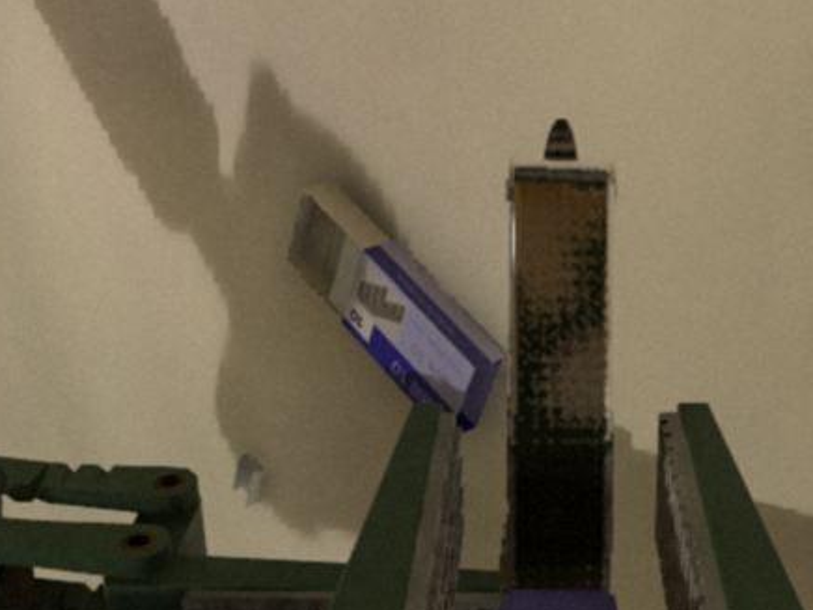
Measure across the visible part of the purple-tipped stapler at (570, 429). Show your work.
Actual span: about 1.5 cm
Edges: (507, 429), (613, 429)
Apparent span = 613 - 507 = 106 px
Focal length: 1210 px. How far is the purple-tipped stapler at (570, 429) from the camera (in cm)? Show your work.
Depth = focal length * actual span / apparent span = 1210 * 1.5 / 106 = 17.1 cm
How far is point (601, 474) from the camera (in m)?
0.169
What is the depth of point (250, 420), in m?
0.433
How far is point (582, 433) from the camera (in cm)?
16.8
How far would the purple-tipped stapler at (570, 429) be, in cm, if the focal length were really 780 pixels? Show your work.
Depth = focal length * actual span / apparent span = 780 * 1.5 / 106 = 11.0 cm
